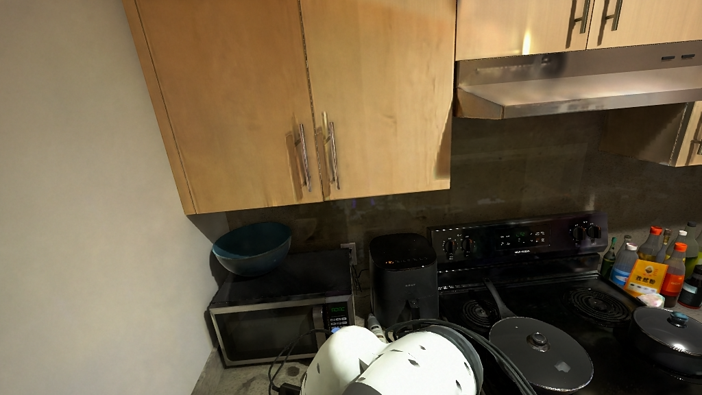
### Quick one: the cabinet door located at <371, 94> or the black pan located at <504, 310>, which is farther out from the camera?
the black pan

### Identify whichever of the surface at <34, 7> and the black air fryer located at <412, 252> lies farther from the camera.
the black air fryer located at <412, 252>

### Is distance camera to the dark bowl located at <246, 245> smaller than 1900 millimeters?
yes

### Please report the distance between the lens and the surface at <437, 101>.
around 853 millimeters

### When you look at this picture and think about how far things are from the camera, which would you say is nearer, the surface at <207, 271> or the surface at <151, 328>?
the surface at <151, 328>

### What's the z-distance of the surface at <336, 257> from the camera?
around 1191 millimeters

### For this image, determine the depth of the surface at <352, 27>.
around 777 millimeters

